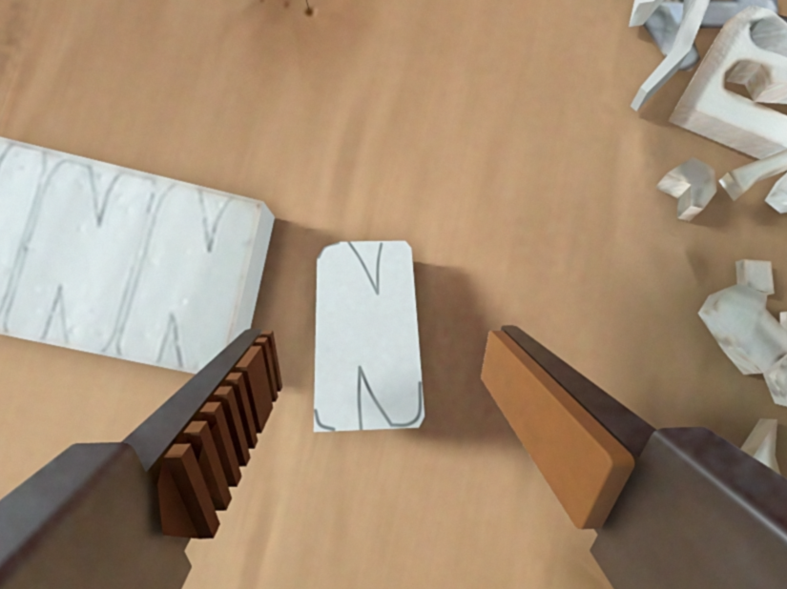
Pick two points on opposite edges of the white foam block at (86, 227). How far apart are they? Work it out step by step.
Real size ≈ 6.4 cm
Edges: (59, 345), (102, 162)
Size in the image = √((102 − 59)² + (345 − 162)²) = 188 px
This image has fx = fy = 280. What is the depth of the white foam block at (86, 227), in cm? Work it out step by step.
Distance = focal length × real size ÷ size in the image = 280 × 6.4 ÷ 188 = 9.5 cm
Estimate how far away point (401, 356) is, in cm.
8.9
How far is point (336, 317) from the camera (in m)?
0.09
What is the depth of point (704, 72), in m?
0.11
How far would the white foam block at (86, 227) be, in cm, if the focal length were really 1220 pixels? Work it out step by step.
Distance = focal length × real size ÷ size in the image = 1220 × 6.4 ÷ 188 = 41.5 cm
